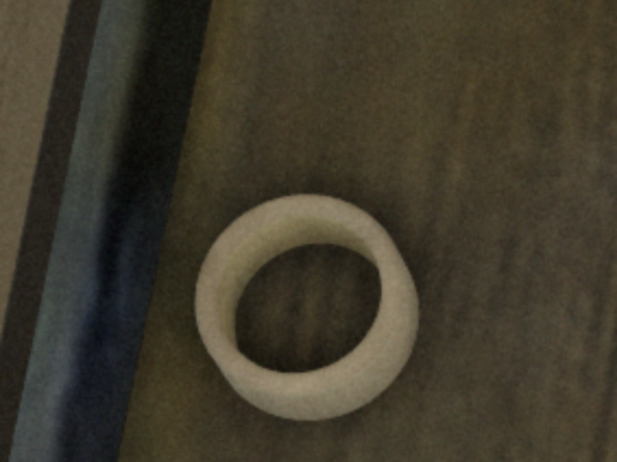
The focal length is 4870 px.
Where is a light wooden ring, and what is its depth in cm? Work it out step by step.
Pixel: (219, 269)
Edges: (250, 211), (366, 405)
Size in pixels = √((366 − 250)² + (405 − 211)²) = 226 px
Actual size ≈ 4.3 cm
Depth = focal length × actual size ÷ size in pixels = 4870 × 4.3 ÷ 226 = 92.7 cm
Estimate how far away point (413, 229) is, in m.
0.931
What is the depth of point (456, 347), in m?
0.919
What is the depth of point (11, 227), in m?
0.801
